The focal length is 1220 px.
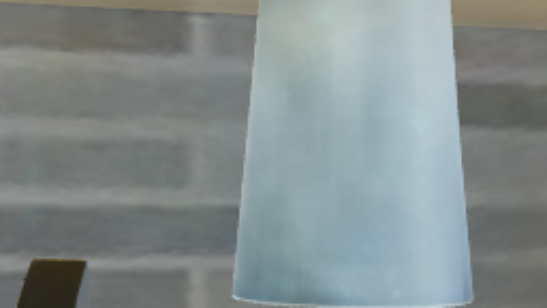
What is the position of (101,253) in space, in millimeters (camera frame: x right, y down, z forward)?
(-43, 25, 300)

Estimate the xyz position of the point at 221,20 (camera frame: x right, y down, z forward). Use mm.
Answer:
(-13, -34, 312)

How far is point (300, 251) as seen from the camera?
0.229 metres

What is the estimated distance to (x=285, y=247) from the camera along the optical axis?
0.231 meters

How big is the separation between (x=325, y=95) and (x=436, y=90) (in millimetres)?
22

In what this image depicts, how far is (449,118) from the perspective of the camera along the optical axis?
0.240 m

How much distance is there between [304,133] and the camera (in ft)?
0.760

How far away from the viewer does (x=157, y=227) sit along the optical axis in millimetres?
305

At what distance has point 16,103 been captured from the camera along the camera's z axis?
0.294 meters

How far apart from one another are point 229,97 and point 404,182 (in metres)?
0.092

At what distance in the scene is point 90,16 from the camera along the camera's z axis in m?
0.300

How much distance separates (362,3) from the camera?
232 mm
